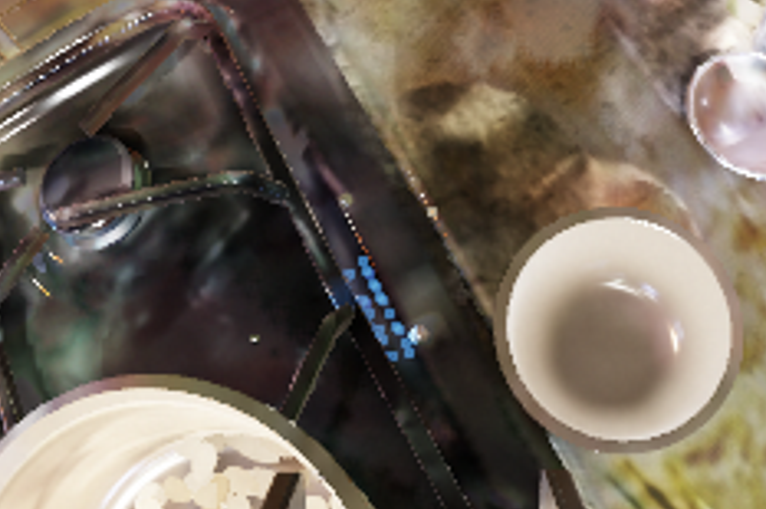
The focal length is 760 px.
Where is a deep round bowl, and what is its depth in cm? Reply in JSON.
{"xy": [626, 307], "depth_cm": 41.6}
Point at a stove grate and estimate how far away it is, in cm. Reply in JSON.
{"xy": [369, 343], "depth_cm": 39.2}
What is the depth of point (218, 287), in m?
0.444
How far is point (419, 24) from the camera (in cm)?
47.4
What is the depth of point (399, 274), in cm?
42.1
